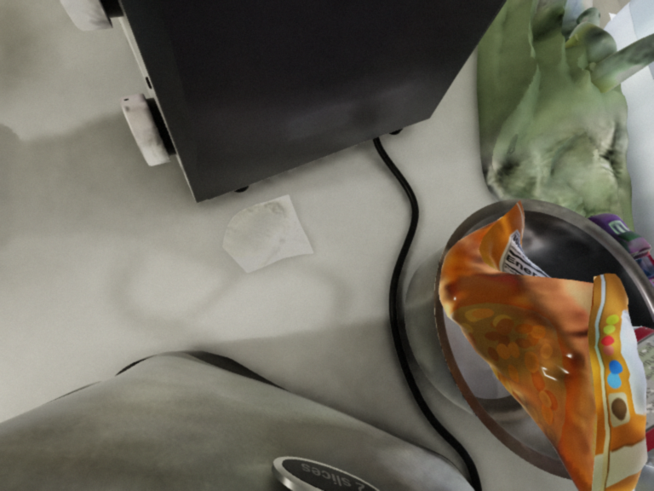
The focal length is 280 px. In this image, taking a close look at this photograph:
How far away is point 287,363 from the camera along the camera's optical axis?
0.216 metres

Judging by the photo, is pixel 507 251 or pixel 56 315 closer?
pixel 507 251

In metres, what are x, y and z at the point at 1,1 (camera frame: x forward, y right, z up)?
(0.279, -0.322, 0.241)

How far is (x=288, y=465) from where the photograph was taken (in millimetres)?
94

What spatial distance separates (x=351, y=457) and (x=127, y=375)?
4.42 inches

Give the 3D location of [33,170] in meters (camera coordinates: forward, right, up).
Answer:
(0.234, -0.244, 0.062)

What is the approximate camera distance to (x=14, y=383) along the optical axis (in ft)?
0.625

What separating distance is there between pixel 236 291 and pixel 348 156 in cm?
16.5

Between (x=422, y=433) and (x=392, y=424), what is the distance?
24 mm

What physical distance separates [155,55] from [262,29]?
0.046 meters

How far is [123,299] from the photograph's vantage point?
8.44 inches

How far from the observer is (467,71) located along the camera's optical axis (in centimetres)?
33.6

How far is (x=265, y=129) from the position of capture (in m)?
0.181

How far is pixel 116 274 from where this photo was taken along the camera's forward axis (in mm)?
219

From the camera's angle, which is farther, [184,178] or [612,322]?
[184,178]

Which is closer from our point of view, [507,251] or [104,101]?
[507,251]

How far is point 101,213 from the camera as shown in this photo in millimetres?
231
